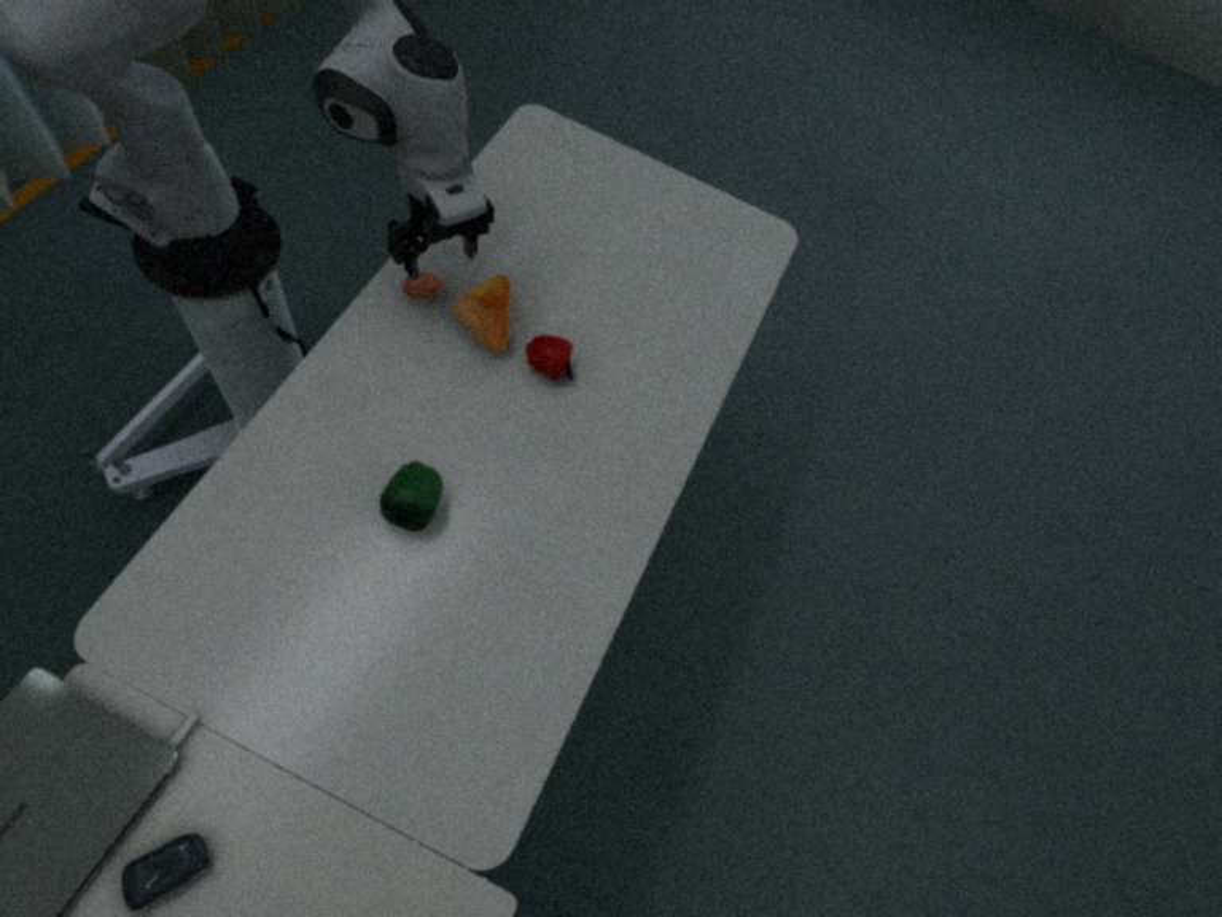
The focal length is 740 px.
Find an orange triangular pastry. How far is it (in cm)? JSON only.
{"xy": [490, 306], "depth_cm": 116.1}
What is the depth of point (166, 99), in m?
1.018
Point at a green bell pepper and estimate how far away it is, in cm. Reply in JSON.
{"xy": [411, 491], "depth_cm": 97.9}
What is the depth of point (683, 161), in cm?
267.8
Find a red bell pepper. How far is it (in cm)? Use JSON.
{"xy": [546, 354], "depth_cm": 113.7}
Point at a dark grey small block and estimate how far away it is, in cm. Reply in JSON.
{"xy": [185, 862], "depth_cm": 80.4}
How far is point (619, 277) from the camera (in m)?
1.299
